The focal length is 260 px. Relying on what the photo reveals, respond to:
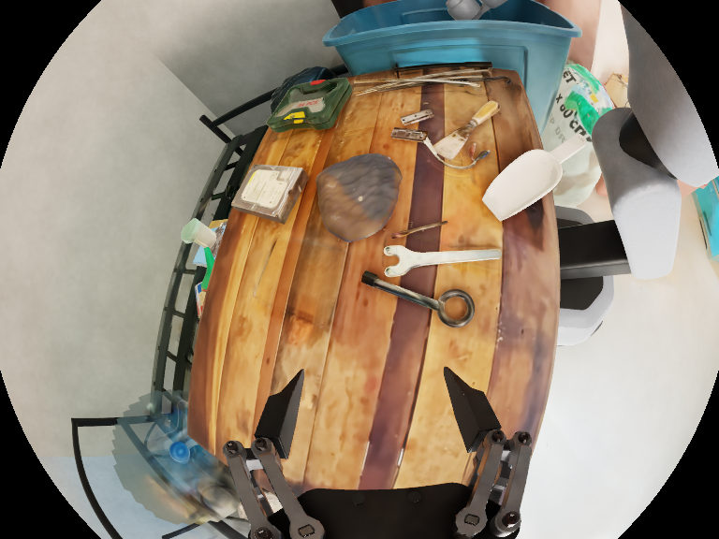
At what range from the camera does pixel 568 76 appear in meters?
0.531

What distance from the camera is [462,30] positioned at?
0.349m

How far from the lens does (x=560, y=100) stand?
600 mm

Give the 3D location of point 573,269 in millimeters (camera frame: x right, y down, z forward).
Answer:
(601, 1, 548)

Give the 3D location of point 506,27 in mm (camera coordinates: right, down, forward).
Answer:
(303, -497, 295)

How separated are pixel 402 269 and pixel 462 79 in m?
0.441

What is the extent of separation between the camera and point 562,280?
0.647 m

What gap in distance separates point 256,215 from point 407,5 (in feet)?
3.072

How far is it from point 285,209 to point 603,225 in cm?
79.8

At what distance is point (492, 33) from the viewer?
0.331m

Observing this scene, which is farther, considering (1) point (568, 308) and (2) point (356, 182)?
(1) point (568, 308)

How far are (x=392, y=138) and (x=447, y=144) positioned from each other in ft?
0.331

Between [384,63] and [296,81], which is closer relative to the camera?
[384,63]

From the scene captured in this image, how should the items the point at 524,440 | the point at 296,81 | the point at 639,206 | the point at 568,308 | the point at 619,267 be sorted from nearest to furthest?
the point at 524,440
the point at 639,206
the point at 619,267
the point at 568,308
the point at 296,81

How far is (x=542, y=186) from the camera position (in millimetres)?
315

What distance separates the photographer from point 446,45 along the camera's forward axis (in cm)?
40.0

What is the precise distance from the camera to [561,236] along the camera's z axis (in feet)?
1.905
